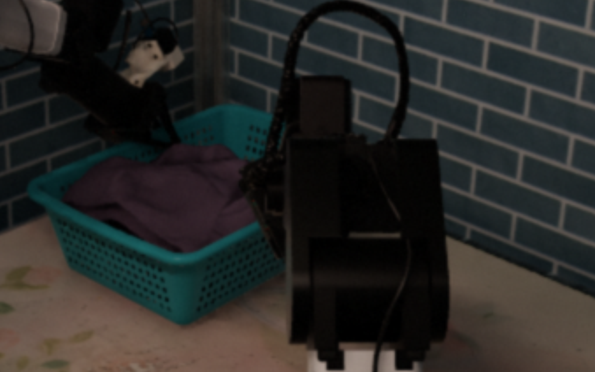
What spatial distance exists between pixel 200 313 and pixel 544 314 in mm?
375

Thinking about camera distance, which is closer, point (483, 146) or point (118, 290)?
point (118, 290)

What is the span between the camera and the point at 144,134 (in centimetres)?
148.4

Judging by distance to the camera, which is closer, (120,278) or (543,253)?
(120,278)

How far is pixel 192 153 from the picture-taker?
146.5cm

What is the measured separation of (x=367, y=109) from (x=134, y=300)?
420mm

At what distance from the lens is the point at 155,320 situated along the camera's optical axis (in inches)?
53.16

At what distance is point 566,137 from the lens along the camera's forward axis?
1.417m

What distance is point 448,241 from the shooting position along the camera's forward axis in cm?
152.9

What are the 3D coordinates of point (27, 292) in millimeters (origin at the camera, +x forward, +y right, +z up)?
(1393, -297, -116)

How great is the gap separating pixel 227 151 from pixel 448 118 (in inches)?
10.68

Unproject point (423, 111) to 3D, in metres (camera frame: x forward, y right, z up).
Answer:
(1.547, 0.155, 0.092)

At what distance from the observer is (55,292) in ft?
4.576

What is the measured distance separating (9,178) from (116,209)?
10.41 inches

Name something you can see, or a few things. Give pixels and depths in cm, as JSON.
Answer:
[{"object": "turquoise plastic basket", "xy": [46, 193], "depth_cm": 137.5}]

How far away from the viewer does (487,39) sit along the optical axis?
1.448 m

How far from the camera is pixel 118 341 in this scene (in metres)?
1.312
